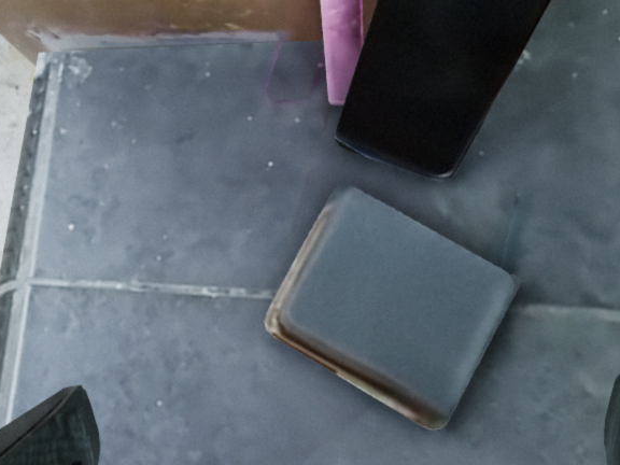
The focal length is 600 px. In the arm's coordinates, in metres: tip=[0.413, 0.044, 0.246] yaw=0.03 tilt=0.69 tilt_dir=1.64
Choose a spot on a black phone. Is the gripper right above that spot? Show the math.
Black phone: pixel (456, 46)
Going straight down, the gripper lands at: (352, 374)
Error right in the picture ≈ 0.053 m
Error up in the picture ≈ 0.144 m
Picture right, in the arm's axes = (cos(yaw), sin(yaw)) = (cos(0.03), sin(0.03)) = (1.000, 0.030)
Picture up, in the arm's axes = (-sin(yaw), cos(yaw)) = (-0.030, 1.000)
Move = error right × picture right + error up × picture up = 0.053 × (1.000, 0.030) + 0.144 × (-0.030, 1.000) = (0.049, 0.146) m
Goal = tip + move = (0.413, 0.044) + (0.049, 0.146) = (0.462, 0.190) m
Length of the move = √(0.049² + 0.146²) = 0.154 m
Lined up (within 0.02 m)? 0.154 ≥ 0.02, so no
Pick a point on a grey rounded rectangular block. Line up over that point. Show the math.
Grey rounded rectangular block: pixel (418, 347)
Going straight down, the gripper lands at: (352, 374)
Error right in the picture ≈ 0.032 m
Error up in the picture ≈ 0.013 m
Picture right, in the arm's axes = (cos(yaw), sin(yaw)) = (cos(0.03), sin(0.03)) = (1.000, 0.030)
Picture up, in the arm's axes = (-sin(yaw), cos(yaw)) = (-0.030, 1.000)
Move = error right × picture right + error up × picture up = 0.032 × (1.000, 0.030) + 0.013 × (-0.030, 1.000) = (0.032, 0.014) m
Goal = tip + move = (0.413, 0.044) + (0.032, 0.014) = (0.445, 0.058) m
Length of the move = √(0.032² + 0.014²) = 0.035 m
Lined up to begin with (within 0.02 m)? 0.035 ≥ 0.02, so no
